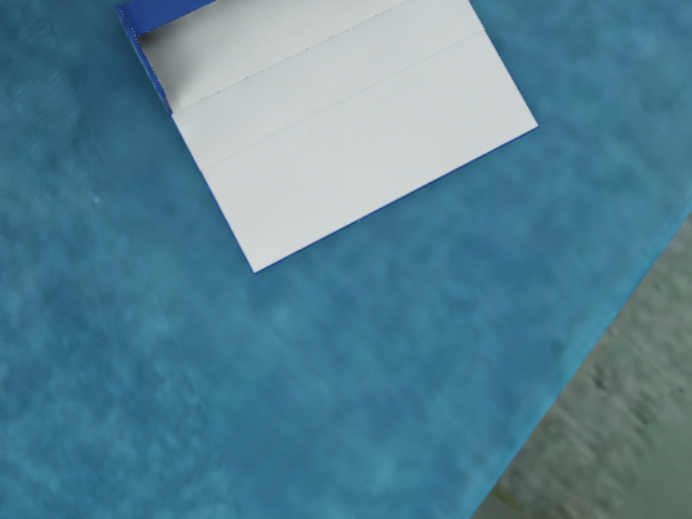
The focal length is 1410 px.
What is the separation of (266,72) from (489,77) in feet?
0.36

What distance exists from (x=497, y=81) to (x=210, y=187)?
5.95 inches

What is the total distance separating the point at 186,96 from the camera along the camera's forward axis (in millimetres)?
697

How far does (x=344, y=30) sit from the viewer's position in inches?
27.72

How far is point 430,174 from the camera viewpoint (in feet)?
2.28

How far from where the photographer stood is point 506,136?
2.291 ft

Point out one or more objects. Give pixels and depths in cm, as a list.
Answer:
- open box [378,28]: 70.5 cm

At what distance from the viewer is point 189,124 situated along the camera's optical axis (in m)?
0.69

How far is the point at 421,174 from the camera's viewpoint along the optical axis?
0.69 meters

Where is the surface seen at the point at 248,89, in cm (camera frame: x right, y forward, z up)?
(-4.8, 69.9, 8.4)

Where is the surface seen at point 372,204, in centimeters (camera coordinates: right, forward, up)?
(1.3, 69.2, 2.7)

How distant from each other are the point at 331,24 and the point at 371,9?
0.070ft

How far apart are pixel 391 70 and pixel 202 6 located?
0.10 m

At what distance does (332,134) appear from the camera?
0.70 metres

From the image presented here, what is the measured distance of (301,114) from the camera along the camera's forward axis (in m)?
0.70
